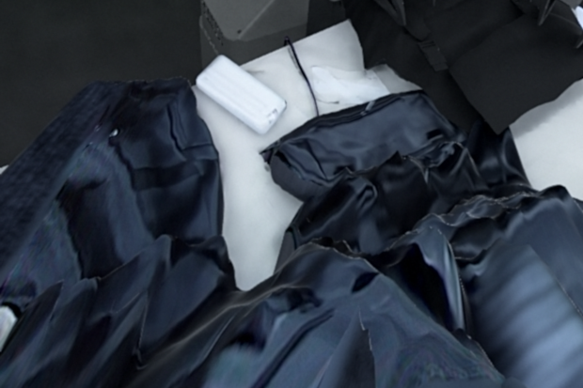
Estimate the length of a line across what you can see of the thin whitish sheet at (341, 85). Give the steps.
True size ≈ 12.1 cm
Edges: (314, 85), (383, 85)
Apparent size = 383 − 314 = 69 px
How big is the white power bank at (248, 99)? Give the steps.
True size ≈ 15.3 cm
Edges: (206, 68), (277, 120)
Apparent size = √((277 − 206)² + (120 − 68)²) = 88 px
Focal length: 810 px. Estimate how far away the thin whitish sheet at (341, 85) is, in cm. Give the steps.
Depth = focal length × true size / apparent size = 810 × 12.1 / 69 = 142.0 cm
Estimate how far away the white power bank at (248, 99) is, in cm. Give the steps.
Depth = focal length × true size / apparent size = 810 × 15.3 / 88 = 140.8 cm
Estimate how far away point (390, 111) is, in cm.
134.0
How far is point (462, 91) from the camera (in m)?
1.353
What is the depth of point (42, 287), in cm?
106.9
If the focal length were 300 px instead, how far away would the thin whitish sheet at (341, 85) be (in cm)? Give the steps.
Depth = focal length × true size / apparent size = 300 × 12.1 / 69 = 52.6 cm
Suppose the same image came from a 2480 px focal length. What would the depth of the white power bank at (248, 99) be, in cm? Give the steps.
Depth = focal length × true size / apparent size = 2480 × 15.3 / 88 = 431.2 cm
